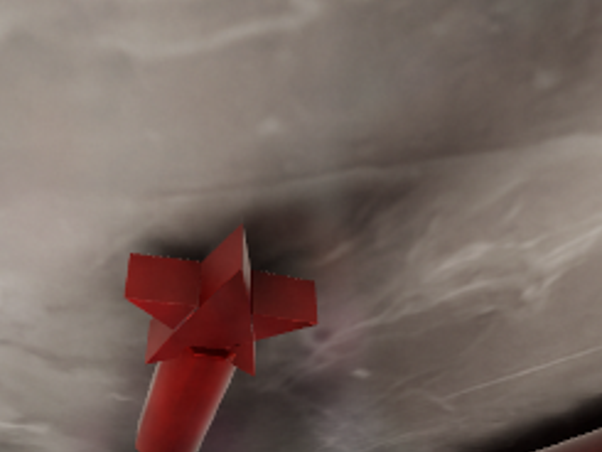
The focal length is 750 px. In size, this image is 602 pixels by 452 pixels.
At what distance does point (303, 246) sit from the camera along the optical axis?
0.452ft

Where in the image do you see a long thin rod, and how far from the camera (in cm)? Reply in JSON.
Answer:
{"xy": [185, 342], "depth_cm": 13.4}

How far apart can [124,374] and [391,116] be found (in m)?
0.088

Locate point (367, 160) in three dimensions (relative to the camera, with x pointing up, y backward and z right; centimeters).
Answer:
(1.1, -12.3, 1.1)

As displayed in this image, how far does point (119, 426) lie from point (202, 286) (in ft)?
0.234

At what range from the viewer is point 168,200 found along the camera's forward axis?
12.7 cm

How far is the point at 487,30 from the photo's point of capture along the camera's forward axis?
10.6 centimetres

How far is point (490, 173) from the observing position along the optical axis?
127mm

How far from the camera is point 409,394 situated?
0.179 metres

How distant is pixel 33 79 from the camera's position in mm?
109

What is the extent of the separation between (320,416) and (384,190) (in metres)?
0.078

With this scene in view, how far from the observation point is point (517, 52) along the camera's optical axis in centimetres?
10.9

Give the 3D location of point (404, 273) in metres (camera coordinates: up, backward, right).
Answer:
(-0.009, -0.145, 0.020)

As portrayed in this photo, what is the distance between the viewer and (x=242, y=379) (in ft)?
0.557
